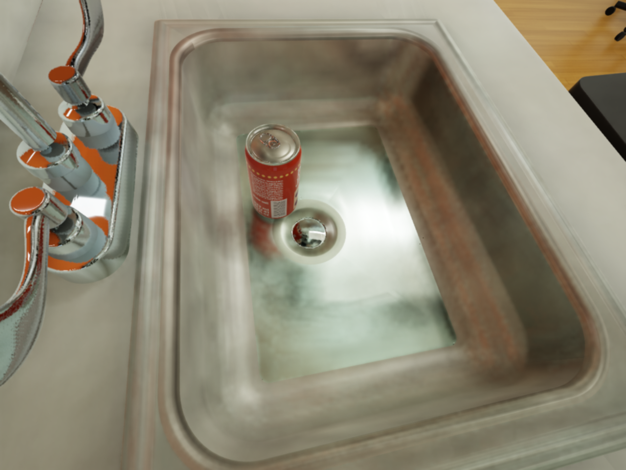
How far away does the faucet handle located at (14, 344) sit from the point where this was shot?
Options: 20.0 cm | 12.3 cm | 7.5 cm | 32.8 cm
Answer:
12.3 cm
the depth at point (270, 232)?
Options: 55.3 cm | 24.2 cm | 36.6 cm
Answer:
36.6 cm
Checking: how far is the red can located at (279, 161) from my camera right now?
Options: 13.0 cm | 28.7 cm | 19.3 cm
Answer:
28.7 cm
I'd like the distance from the camera to point (175, 75).
Options: 31.2 cm | 66.7 cm | 14.6 cm
Answer:
31.2 cm
Depth estimate for the faucet spout located at (19, 115), please.
Options: 16.5 cm | 30.0 cm | 5.0 cm | 9.1 cm
Answer:
16.5 cm
Check: point (308, 11) nearer than 50 cm to camera?
Options: Yes | No
Answer:
Yes
What distance separates point (49, 34) from the camera?
Options: 15.5 cm | 22.4 cm | 32.3 cm | 46.7 cm
Answer:
32.3 cm
Compare the depth of point (202, 323) and point (33, 362). Which is farther?
Options: point (33, 362) | point (202, 323)
Answer:
point (202, 323)
